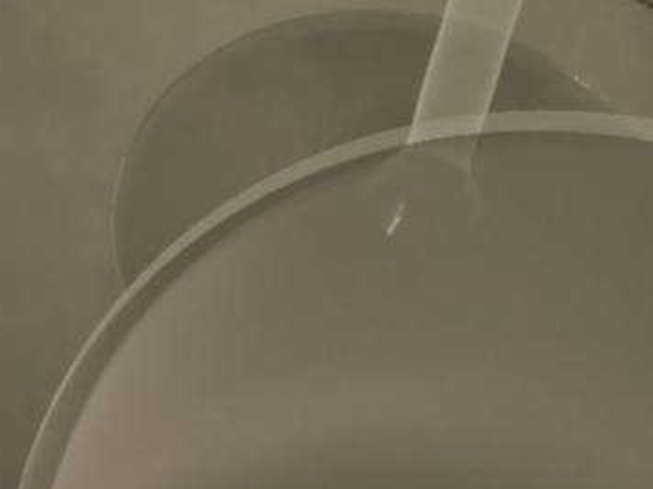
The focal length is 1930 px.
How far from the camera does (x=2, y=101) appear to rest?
25.3 centimetres

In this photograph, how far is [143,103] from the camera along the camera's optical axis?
256 mm

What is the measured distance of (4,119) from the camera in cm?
25.1

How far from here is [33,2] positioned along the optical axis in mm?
263

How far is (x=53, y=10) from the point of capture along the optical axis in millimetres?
263

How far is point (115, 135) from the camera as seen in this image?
252 mm

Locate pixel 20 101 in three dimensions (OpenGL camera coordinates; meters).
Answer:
(-0.040, 0.019, -0.253)

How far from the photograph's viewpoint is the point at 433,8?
0.27m

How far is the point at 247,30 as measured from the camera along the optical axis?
0.27 m

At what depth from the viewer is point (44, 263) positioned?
9.40 inches

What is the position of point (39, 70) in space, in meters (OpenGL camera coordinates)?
(-0.038, 0.023, -0.256)

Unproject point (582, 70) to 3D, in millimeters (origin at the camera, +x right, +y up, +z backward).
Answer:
(36, 25, -271)
